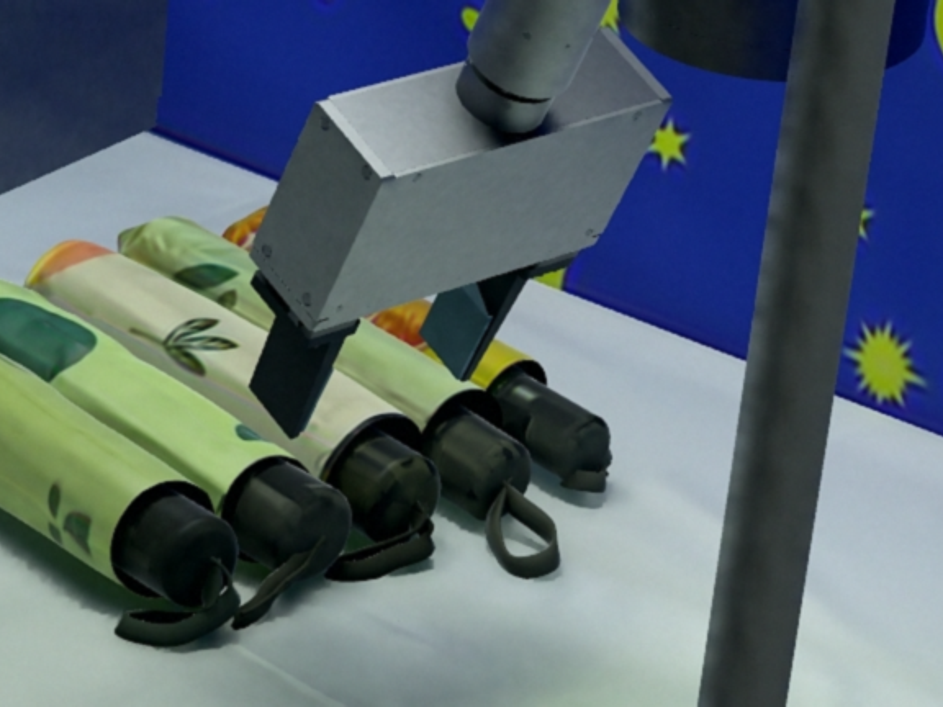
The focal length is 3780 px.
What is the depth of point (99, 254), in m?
1.783
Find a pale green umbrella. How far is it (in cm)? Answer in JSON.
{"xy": [488, 455], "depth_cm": 167.1}
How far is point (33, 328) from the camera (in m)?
1.703
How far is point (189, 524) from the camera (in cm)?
155.2
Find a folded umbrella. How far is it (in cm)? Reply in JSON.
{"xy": [157, 549], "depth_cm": 155.2}
